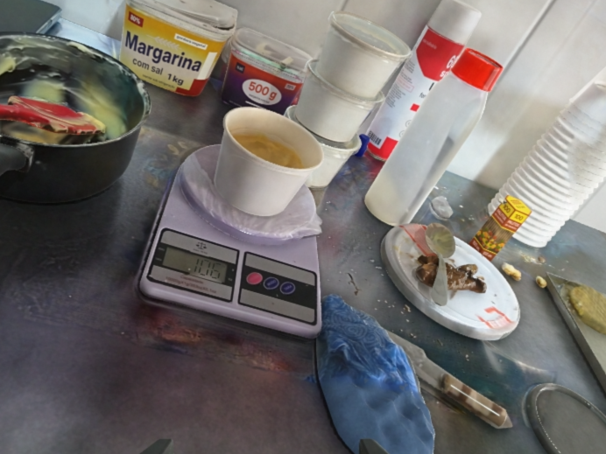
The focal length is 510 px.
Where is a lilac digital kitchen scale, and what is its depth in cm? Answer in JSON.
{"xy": [202, 268], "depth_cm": 42.4}
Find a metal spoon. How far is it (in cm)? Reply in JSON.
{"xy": [438, 235], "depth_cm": 62.1}
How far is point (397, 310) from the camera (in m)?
0.508
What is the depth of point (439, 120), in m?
0.568
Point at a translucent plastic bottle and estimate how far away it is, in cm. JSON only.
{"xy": [419, 153], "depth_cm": 58.9}
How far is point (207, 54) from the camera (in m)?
0.670
